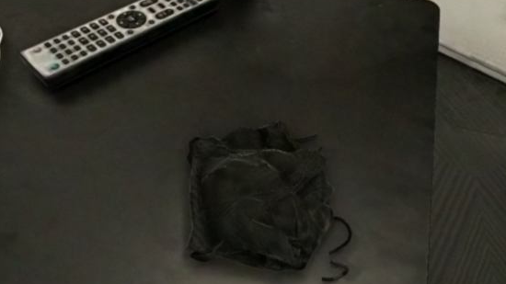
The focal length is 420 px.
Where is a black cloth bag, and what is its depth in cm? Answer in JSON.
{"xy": [278, 229], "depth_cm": 29.8}
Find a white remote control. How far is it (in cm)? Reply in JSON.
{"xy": [130, 32], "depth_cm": 42.2}
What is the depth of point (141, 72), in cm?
42.1
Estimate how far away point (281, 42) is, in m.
0.469
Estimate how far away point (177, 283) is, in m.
0.299
